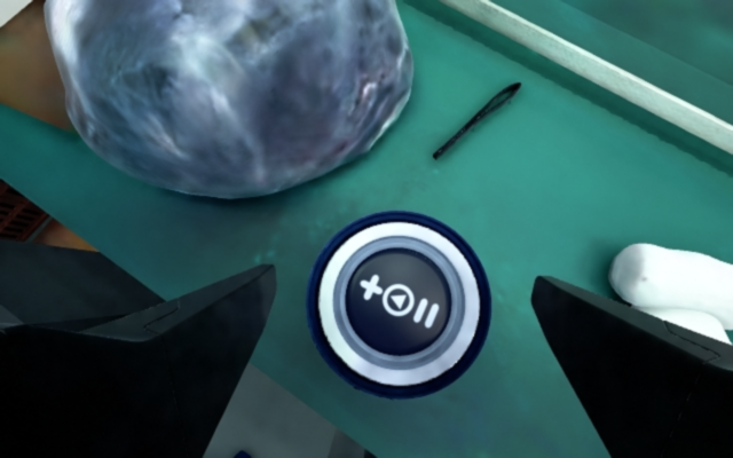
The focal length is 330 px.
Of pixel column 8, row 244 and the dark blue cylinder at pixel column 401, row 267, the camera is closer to the dark blue cylinder at pixel column 401, row 267.
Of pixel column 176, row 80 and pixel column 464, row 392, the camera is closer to pixel column 176, row 80.
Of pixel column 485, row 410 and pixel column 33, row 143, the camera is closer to pixel column 485, row 410.
